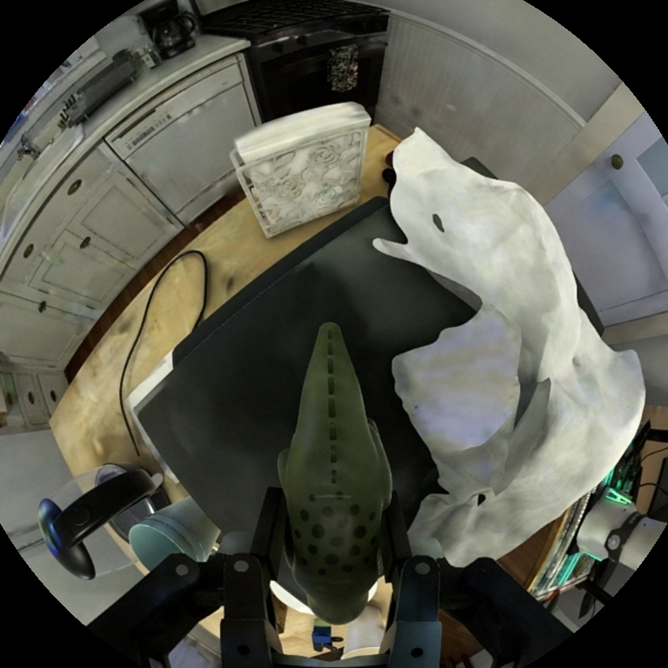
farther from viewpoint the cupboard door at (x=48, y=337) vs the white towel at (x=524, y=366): The cupboard door.
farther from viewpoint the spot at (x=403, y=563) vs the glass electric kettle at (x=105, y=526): The glass electric kettle at (x=105, y=526).
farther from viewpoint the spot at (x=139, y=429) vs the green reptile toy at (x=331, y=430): The spot at (x=139, y=429).
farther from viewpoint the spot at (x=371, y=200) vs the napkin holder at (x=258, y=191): The napkin holder at (x=258, y=191).
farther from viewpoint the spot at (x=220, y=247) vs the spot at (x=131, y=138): The spot at (x=131, y=138).
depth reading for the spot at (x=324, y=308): 15.8 cm.
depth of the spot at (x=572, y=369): 12.7 cm.
